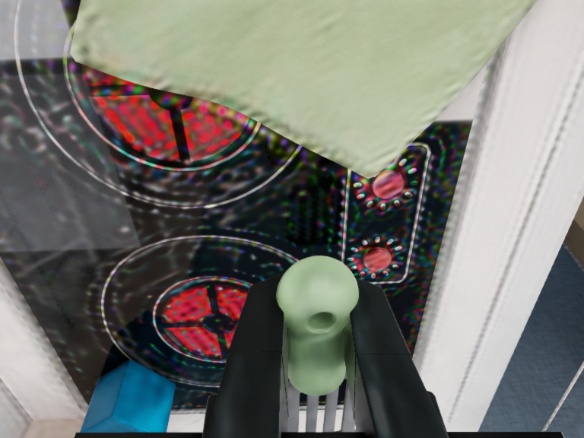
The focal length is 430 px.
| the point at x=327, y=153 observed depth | 148 mm |
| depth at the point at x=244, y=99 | 135 mm |
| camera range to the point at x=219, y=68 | 129 mm |
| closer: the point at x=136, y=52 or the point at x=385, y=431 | the point at x=385, y=431 |
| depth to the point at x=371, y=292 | 110 mm |
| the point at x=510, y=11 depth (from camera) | 121 mm |
